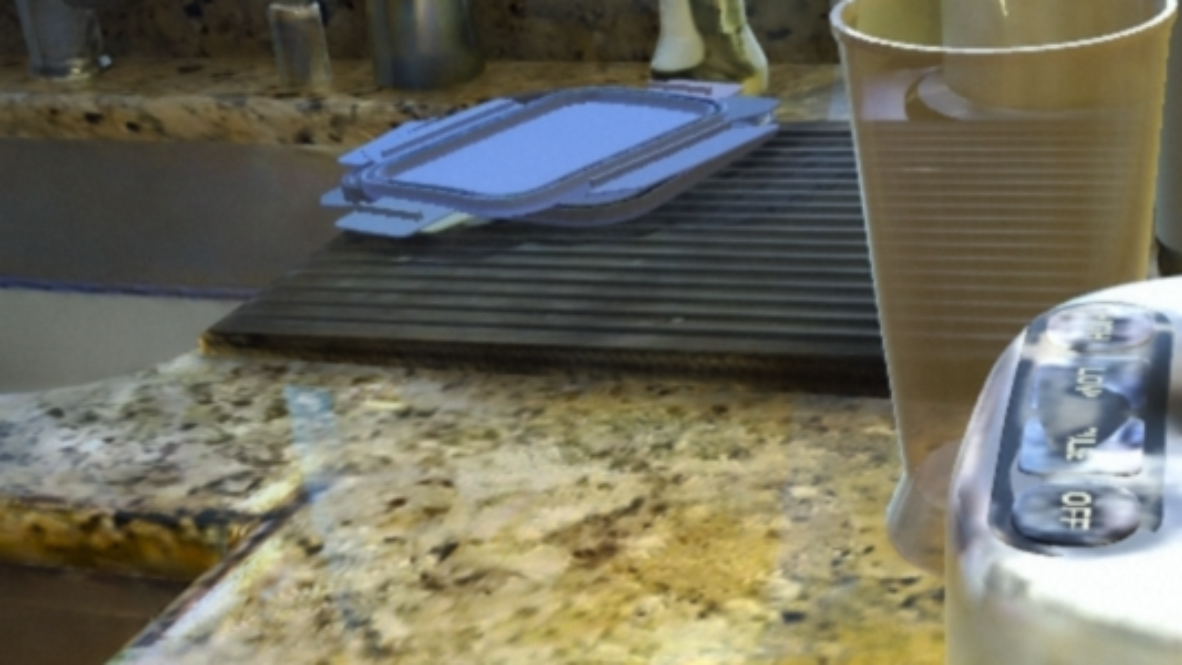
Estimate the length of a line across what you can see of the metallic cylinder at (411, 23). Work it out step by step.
Physical span ≈ 6.8 cm
Edge pixels: (368, 27), (474, 18)
Apparent span = √((474 - 368)² + (27 - 18)²) = 106 px
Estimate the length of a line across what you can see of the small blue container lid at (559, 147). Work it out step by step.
Physical span ≈ 21.8 cm
Edge pixels: (361, 185), (775, 107)
Apparent span = √((775 - 361)² + (185 - 107)²) = 421 px
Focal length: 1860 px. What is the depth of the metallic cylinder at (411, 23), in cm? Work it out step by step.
Distance = focal length × physical span / apparent span = 1860 × 6.8 / 106 = 119.3 cm
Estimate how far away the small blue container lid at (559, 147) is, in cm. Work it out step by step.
Distance = focal length × physical span / apparent span = 1860 × 21.8 / 421 = 96.3 cm
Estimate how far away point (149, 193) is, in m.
1.268
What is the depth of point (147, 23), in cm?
133.4
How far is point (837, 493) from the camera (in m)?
0.684
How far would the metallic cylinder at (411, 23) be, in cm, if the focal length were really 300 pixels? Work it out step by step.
Distance = focal length × physical span / apparent span = 300 × 6.8 / 106 = 19.2 cm
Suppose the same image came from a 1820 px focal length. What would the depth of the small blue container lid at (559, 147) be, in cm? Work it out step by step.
Distance = focal length × physical span / apparent span = 1820 × 21.8 / 421 = 94.2 cm
